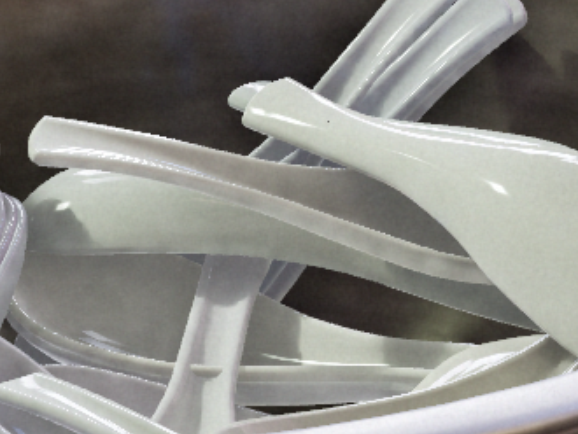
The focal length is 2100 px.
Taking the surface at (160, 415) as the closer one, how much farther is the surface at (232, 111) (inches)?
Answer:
3.0
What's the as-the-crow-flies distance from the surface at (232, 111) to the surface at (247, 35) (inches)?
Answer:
0.7
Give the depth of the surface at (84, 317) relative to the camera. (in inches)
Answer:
16.5
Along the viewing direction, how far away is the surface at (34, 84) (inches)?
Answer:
17.8
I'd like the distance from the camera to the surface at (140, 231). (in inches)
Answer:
16.1
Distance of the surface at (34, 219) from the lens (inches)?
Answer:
16.6
